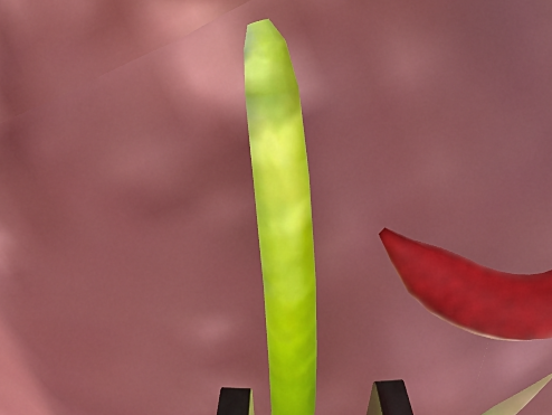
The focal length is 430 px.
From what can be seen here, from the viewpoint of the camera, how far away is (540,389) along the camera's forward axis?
109mm

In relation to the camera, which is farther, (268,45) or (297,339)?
(297,339)

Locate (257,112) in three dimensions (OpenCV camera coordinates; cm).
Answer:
(-0.3, -1.6, 7.1)

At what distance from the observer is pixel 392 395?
83 mm

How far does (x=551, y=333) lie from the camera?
0.08 m

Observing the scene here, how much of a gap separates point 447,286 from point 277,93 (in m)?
0.05

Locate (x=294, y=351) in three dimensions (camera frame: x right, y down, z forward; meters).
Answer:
(0.004, 0.031, 0.089)

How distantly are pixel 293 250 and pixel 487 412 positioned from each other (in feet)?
0.30

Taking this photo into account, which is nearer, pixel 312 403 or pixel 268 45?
pixel 268 45

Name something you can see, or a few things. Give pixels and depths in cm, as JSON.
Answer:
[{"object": "long green pepper", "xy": [267, 53], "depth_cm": 6.8}]

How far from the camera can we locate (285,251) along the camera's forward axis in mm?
80

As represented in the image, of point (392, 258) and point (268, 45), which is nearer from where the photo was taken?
point (268, 45)

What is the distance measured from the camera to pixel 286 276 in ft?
0.27

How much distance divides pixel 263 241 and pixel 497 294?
0.05 meters

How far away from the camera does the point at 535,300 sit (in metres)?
0.08

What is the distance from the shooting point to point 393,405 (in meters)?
0.08

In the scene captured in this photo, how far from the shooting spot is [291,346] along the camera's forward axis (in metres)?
0.09
